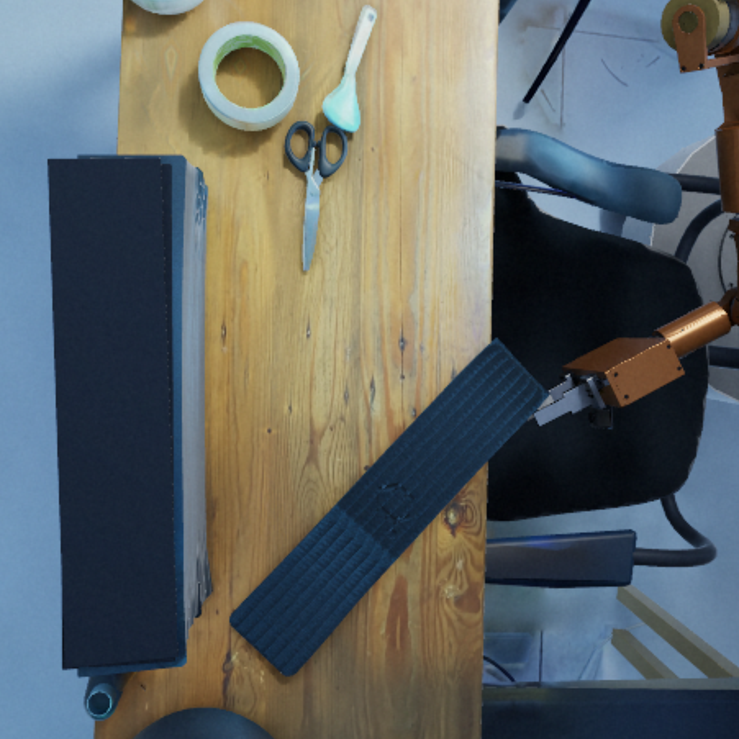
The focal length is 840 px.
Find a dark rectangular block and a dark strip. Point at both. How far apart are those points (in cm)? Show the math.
Dark rectangular block: pixel (112, 430), depth ≈ 71.3 cm
Dark strip: pixel (453, 444), depth ≈ 95.5 cm
Difference across the image ≈ 29.7 cm
Depth difference = 95.5 − 71.3 = 24.2 cm
Total distance = √(difference across the image² + depth difference²) = √(29.7² + 24.2²) = 38.3 cm
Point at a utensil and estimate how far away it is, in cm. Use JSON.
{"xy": [341, 113], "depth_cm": 91.8}
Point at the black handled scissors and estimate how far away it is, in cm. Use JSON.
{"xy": [312, 217], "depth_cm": 92.7}
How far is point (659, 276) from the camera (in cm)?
127.7
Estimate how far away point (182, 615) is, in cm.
72.5
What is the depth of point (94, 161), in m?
0.713
